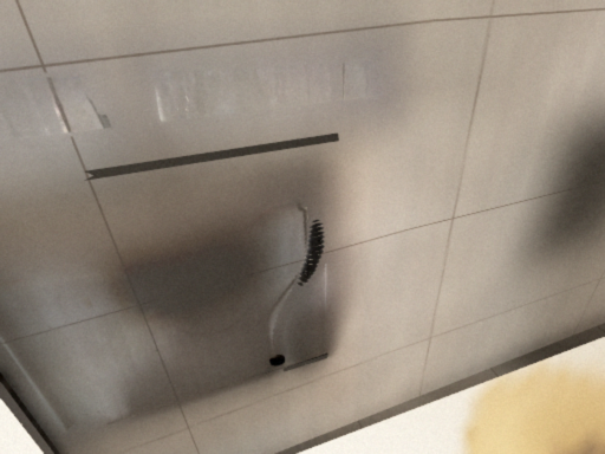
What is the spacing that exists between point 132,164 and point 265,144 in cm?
16.9

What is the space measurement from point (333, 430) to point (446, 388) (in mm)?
339

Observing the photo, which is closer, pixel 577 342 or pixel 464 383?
pixel 464 383

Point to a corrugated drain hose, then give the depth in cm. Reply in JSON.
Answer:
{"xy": [316, 239], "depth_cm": 60.3}

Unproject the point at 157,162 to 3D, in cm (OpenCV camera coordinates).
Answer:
(-18.2, -8.1, 46.1)

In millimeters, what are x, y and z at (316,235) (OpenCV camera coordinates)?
(22, 14, 599)

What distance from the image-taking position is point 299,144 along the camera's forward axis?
51.6 centimetres

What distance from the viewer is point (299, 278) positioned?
63.8 centimetres

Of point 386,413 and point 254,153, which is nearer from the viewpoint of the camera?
point 254,153

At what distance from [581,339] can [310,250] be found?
105.7 centimetres

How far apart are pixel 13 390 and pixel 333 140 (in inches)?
23.84

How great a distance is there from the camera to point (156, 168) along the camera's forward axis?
18.27 inches

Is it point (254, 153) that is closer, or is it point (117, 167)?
point (117, 167)

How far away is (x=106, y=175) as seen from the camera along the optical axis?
0.448 meters

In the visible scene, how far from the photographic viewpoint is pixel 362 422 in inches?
37.27

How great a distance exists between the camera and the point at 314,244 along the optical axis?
0.607m

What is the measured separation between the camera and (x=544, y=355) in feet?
3.610

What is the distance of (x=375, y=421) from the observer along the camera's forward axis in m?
0.948
